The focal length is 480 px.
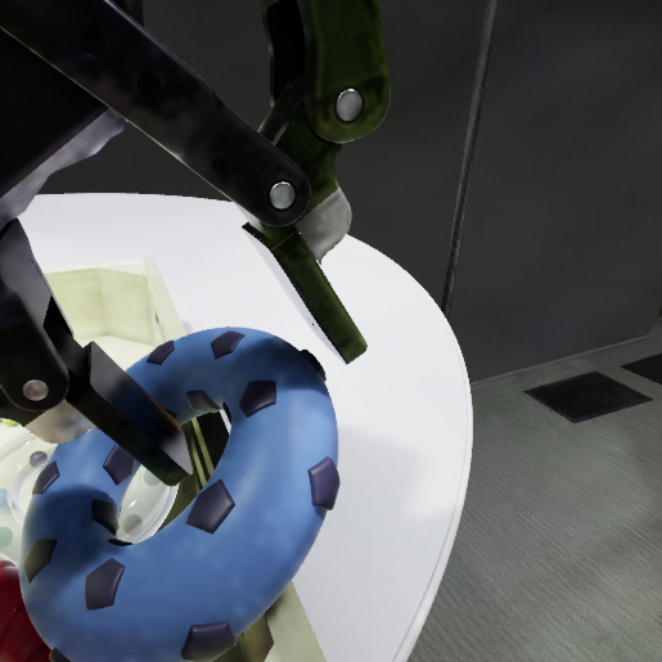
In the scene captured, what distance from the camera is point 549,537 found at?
157.6 cm

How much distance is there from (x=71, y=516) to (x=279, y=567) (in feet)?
0.201

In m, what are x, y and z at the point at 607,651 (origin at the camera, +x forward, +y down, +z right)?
(1.290, 0.753, 0.600)

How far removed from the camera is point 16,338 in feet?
0.252

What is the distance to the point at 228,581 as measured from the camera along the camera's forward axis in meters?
0.085

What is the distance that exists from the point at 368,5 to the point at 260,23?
53.64 inches

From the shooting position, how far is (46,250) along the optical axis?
0.466 m

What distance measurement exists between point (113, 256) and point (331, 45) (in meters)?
0.440

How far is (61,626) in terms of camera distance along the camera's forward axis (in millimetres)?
87

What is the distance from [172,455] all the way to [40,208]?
0.687 meters

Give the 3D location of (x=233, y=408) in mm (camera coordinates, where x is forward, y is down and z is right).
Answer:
(114, 19, -26)

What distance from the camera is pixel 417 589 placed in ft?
0.563

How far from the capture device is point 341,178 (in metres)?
1.525

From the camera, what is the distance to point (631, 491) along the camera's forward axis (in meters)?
1.799
